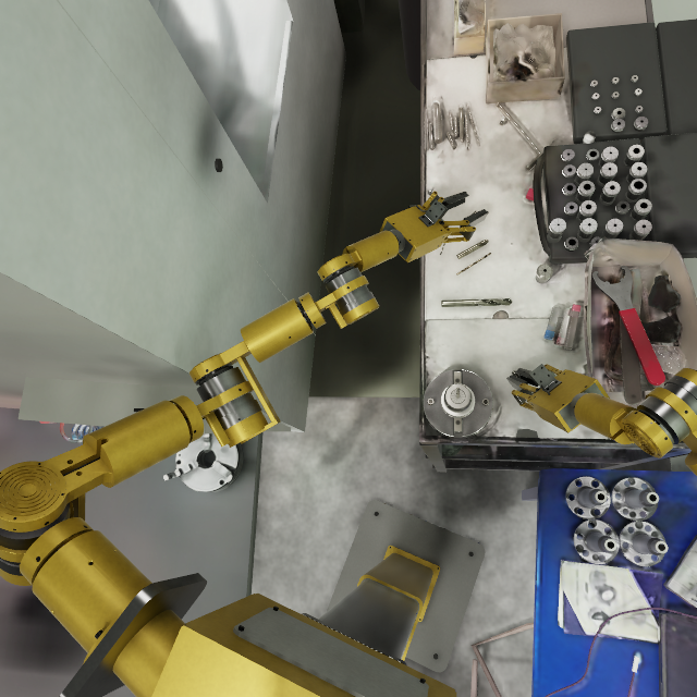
point x=367, y=506 observed depth: 2.16 m
the black rag at x=660, y=301 depth value: 1.10 m
viewer distance to the silver flanged shaft at x=607, y=549: 1.21 m
measured depth of the white paper note at x=597, y=598: 1.30 m
the cardboard box at x=521, y=50 / the black rag at x=660, y=301 distance: 0.62 m
estimated 3D distance, the silver flanged shaft at x=607, y=549 to the blue table at x=555, y=545: 0.16 m
